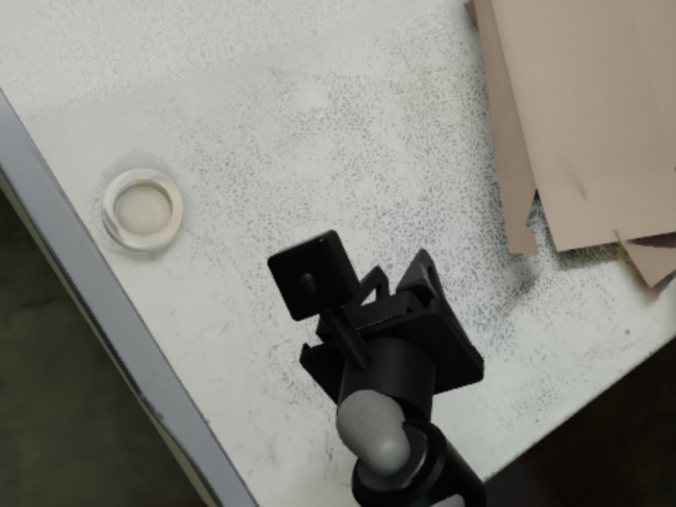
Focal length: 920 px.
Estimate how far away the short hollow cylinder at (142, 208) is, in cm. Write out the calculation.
Real span ≈ 6.4 cm
Endpoints: (142, 169), (142, 252)
Apparent span = 252 − 169 = 83 px
Distance from the camera = focal length × real span ÷ apparent span = 920 × 6.4 ÷ 83 = 70.9 cm
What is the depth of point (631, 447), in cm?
166.3
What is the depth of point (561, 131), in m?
0.789
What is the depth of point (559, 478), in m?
1.629
